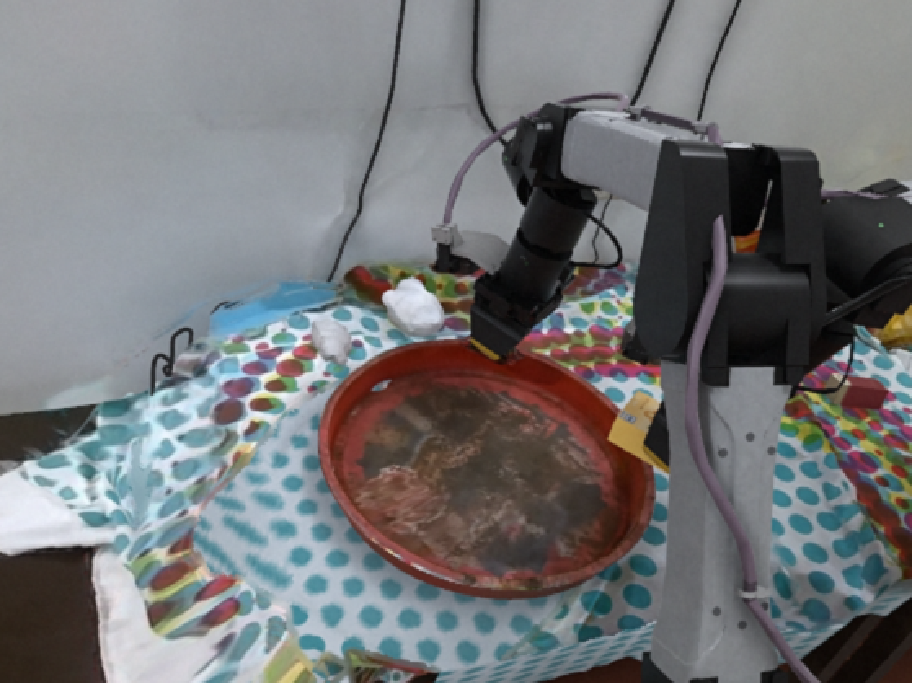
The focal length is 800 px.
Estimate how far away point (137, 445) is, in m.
0.886
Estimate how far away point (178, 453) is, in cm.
84.5
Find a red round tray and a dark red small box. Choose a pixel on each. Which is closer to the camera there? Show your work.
Red round tray: pixel (472, 444), depth ≈ 84.3 cm
Dark red small box: pixel (873, 398), depth ≈ 98.6 cm
Depths: 84.3 < 98.6
Closer: red round tray
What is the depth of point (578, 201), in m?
0.705
